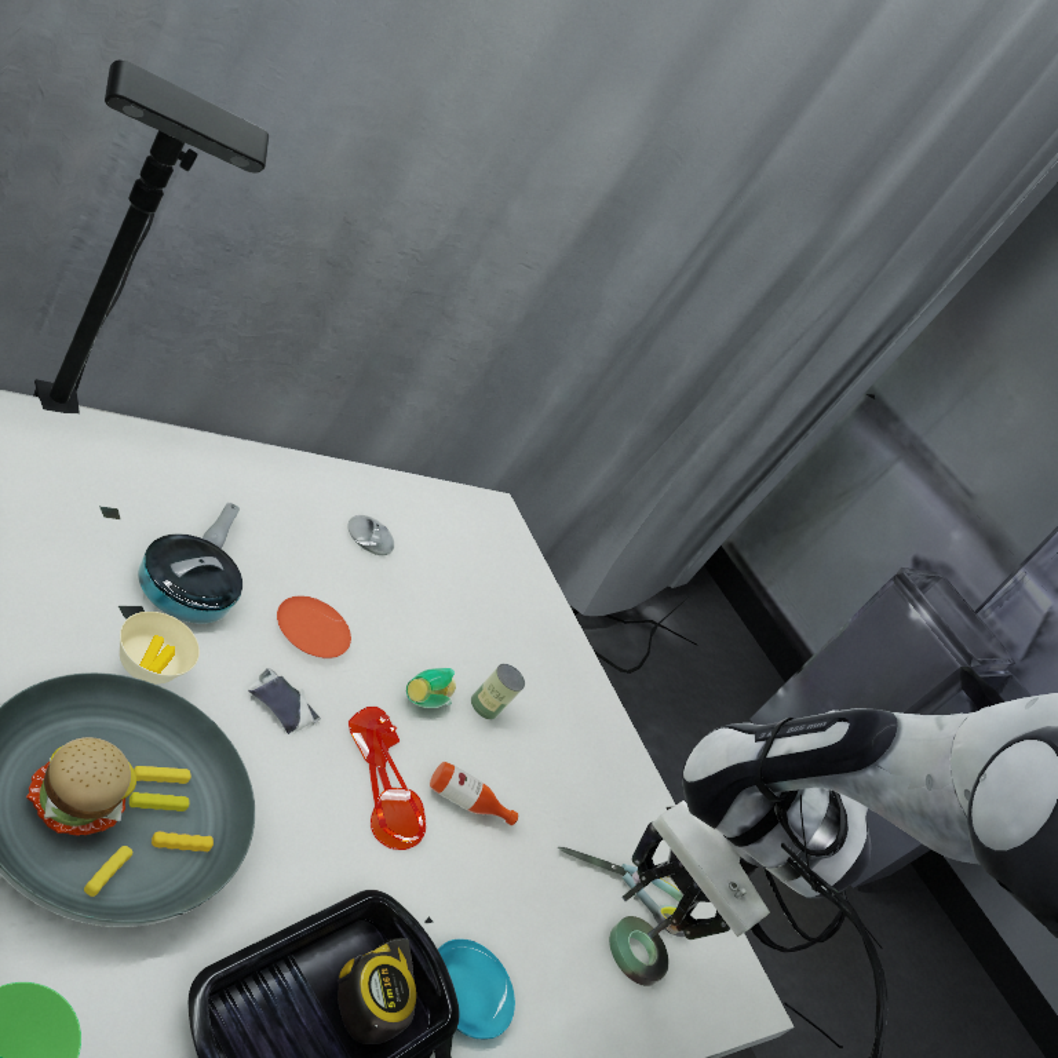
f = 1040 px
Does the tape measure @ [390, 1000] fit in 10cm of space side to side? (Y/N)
Y
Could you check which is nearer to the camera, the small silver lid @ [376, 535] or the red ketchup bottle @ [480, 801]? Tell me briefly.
The red ketchup bottle is nearer the lens.
